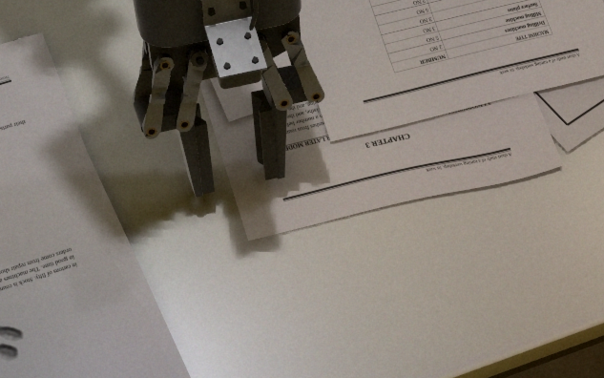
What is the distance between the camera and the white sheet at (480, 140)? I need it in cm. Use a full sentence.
As far as I can tell, the white sheet at (480, 140) is 102.2cm from the camera.
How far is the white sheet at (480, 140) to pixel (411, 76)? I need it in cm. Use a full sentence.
The distance of the white sheet at (480, 140) from pixel (411, 76) is about 6.2cm.
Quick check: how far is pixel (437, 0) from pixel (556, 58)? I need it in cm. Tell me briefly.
The 3D distance between pixel (437, 0) and pixel (556, 58) comes to 8.8cm.
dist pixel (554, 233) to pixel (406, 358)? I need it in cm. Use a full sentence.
A straight line from pixel (554, 233) to pixel (406, 358) would be 13.0cm long.
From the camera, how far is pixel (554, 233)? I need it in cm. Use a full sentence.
As far as I can tell, pixel (554, 233) is 99.7cm from the camera.
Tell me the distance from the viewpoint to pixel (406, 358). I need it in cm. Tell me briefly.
Along the camera's viewing axis, pixel (406, 358) is 95.1cm out.
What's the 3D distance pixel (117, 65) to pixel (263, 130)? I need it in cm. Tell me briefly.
The estimated distance from pixel (263, 130) to pixel (117, 65) is 13.4cm.
